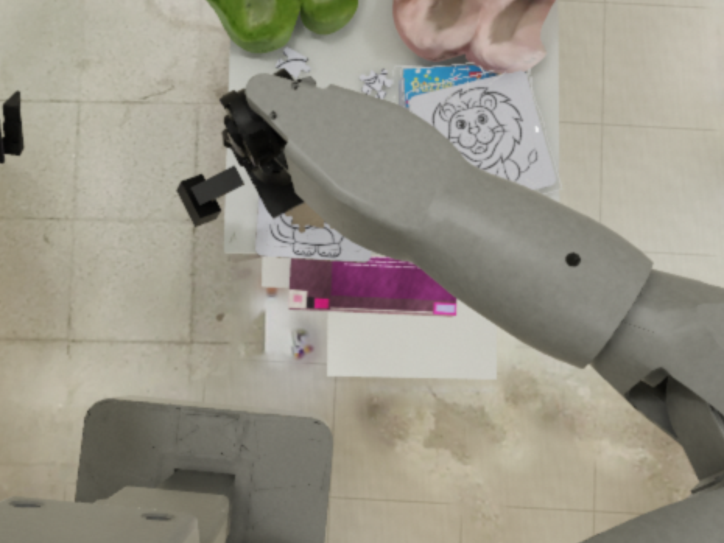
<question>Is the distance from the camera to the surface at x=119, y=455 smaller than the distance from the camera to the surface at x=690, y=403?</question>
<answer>No</answer>
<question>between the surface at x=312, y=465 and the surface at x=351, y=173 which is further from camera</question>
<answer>Measured from the camera, the farther of the surface at x=312, y=465 and the surface at x=351, y=173 is the surface at x=312, y=465.</answer>
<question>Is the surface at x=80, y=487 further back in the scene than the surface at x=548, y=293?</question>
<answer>Yes</answer>
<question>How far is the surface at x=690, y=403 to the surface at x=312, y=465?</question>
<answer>Measured point to point, the surface at x=690, y=403 and the surface at x=312, y=465 are 1062 millimetres apart.</answer>
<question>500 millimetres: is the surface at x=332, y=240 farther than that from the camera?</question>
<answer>Yes</answer>
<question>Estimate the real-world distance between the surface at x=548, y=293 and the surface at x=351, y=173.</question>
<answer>The straight-line distance between the surface at x=548, y=293 and the surface at x=351, y=173 is 167 millimetres.</answer>
